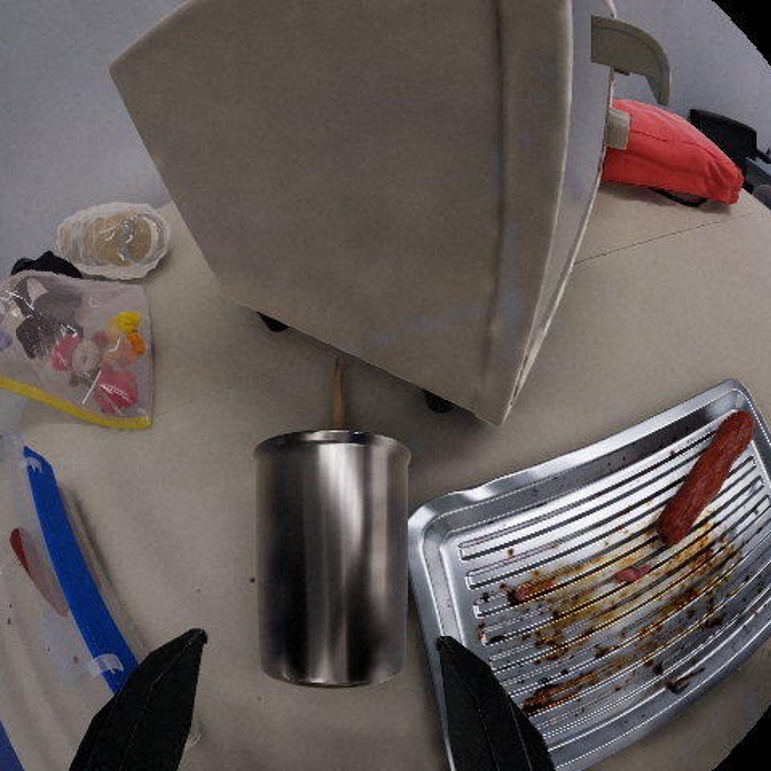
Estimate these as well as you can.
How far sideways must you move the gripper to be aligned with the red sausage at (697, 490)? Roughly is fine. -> The lateral shift required before the jaws line up with the red sausage at (697, 490) is 16 cm right.
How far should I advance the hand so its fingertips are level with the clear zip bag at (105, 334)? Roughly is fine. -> Only counting the approach direction, the clear zip bag at (105, 334) is forward of the fingertip plane by 15 cm.
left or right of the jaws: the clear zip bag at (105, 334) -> With respect to the fingers, the clear zip bag at (105, 334) is located on the left.
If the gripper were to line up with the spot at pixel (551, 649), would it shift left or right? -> In this image, the spot at pixel (551, 649) sits on the gripper's right.
